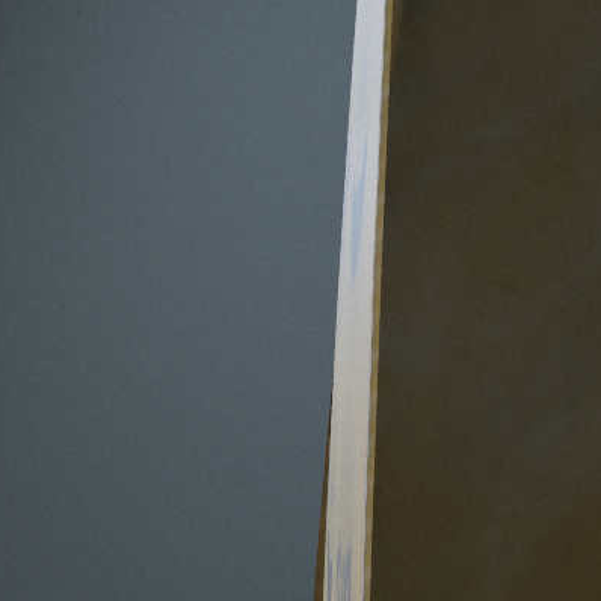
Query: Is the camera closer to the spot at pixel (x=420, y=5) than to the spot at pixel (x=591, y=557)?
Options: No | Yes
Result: Yes
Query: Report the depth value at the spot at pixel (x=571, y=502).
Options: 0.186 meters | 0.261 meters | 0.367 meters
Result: 0.261 meters
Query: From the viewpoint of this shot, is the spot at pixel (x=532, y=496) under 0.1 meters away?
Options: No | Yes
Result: No
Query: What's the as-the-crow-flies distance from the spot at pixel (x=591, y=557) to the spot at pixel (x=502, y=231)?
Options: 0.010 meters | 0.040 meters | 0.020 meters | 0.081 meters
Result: 0.081 meters
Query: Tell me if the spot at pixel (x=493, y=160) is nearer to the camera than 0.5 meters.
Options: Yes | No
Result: Yes
